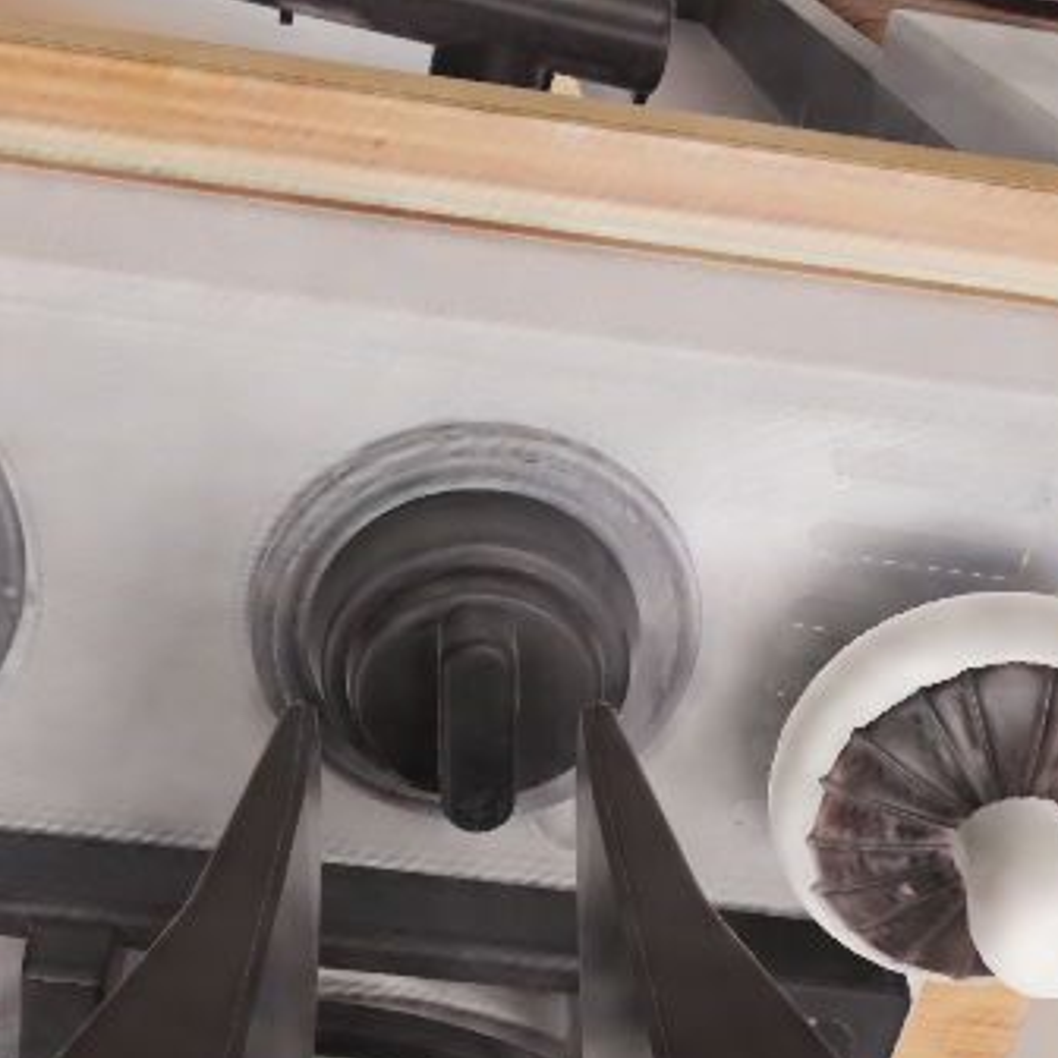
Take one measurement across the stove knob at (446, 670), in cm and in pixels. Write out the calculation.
Physical span ≈ 3.5 cm
Edge pixels: (369, 765), (573, 516)
Span in the image = √((573 - 369)² + (765 - 516)²) = 322 px
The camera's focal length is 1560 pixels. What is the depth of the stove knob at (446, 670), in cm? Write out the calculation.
Distance = focal length · physical span / span in the image = 1560 · 3.5 / 322 = 17.0 cm
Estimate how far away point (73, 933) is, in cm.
17.8
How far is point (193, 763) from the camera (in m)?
0.181
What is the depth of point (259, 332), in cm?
15.5
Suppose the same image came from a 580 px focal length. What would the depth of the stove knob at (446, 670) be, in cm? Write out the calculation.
Distance = focal length · physical span / span in the image = 580 · 3.5 / 322 = 6.3 cm
